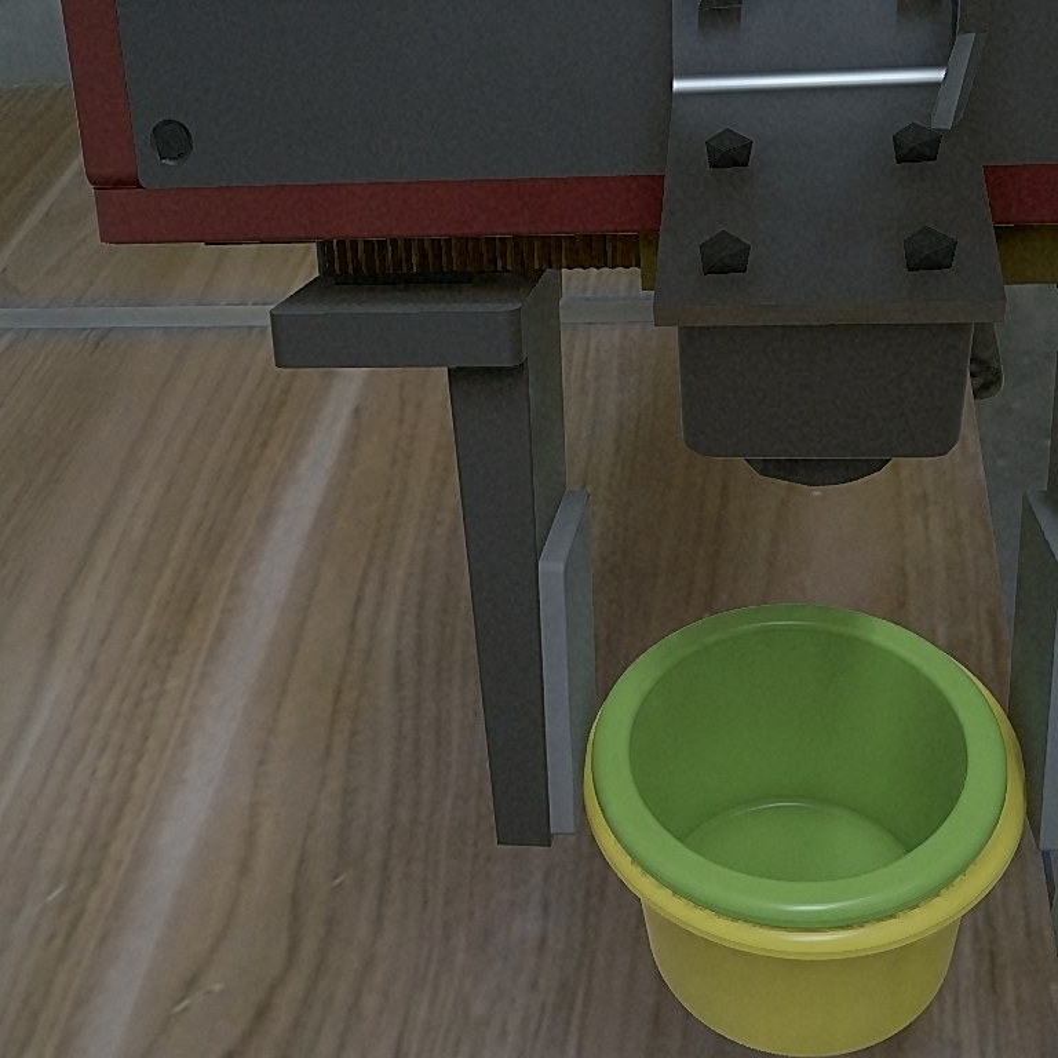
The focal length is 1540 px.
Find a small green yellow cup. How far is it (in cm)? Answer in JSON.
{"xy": [865, 783], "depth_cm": 22.0}
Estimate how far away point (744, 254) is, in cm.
12.3
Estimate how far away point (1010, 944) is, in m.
0.356
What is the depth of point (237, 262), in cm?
63.3
